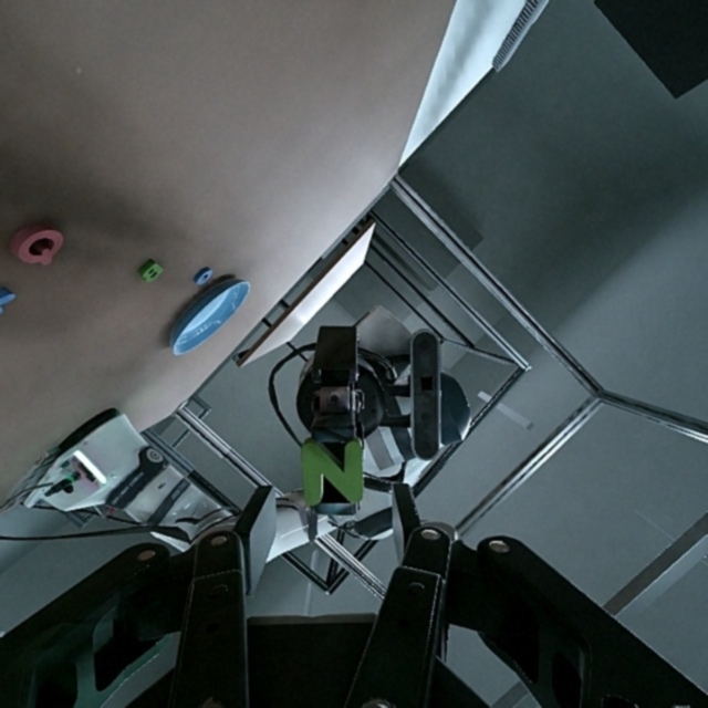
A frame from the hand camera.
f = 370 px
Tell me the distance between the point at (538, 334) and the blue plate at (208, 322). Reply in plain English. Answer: Looks like 45.5in.
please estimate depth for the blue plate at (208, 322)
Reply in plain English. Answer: The depth is 31.7in.
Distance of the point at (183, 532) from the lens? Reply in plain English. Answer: The point at (183, 532) sits about 26.7in away.
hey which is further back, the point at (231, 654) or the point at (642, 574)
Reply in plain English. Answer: Looks like the point at (642, 574).
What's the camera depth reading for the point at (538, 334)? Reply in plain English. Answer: I'd say 54.2in.
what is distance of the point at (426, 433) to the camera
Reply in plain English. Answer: Roughly 13.1in from the viewpoint.
